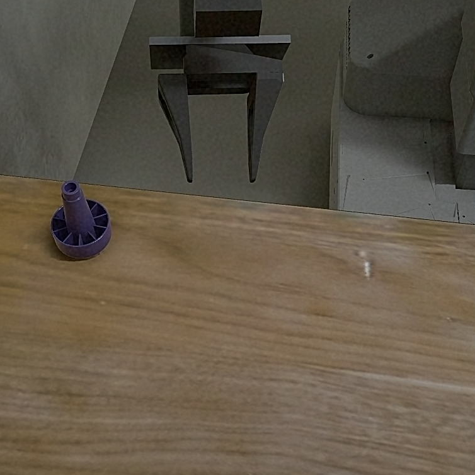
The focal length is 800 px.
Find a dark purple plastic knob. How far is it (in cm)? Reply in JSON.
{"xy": [87, 218], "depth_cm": 47.6}
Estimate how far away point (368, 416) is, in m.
0.420
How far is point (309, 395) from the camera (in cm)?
42.9
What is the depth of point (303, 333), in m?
0.451
